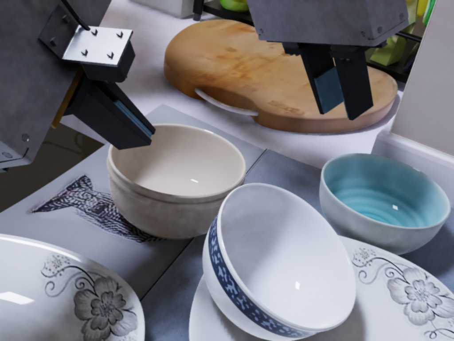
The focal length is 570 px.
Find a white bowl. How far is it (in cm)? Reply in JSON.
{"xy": [279, 293], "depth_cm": 44.5}
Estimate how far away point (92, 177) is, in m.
0.566
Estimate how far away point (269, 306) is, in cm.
43.2
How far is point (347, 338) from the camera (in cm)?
42.9
